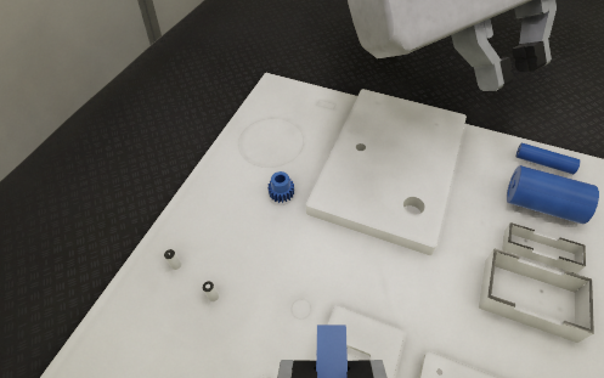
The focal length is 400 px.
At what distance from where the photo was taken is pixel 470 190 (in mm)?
344

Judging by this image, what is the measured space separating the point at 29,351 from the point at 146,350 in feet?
0.269

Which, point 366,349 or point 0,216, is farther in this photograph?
point 0,216

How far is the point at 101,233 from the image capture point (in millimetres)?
343

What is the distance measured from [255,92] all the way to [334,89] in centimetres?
8.6

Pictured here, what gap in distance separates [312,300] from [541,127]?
0.290 meters

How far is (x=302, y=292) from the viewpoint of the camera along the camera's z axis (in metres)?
0.299

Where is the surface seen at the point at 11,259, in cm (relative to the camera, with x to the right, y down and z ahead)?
(-22.6, 5.4, 33.3)

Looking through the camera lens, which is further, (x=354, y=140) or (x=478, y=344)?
(x=354, y=140)

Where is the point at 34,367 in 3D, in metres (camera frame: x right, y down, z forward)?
(-0.176, 0.117, 0.286)

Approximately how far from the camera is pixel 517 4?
0.235 meters

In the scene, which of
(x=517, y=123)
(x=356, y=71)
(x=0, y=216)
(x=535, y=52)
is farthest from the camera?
(x=356, y=71)

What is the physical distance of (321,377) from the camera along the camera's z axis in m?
0.153

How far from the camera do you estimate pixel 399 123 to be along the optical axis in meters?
0.374

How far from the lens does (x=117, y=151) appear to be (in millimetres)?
395

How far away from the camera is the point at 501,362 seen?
0.871 ft

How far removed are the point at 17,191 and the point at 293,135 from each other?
249 mm
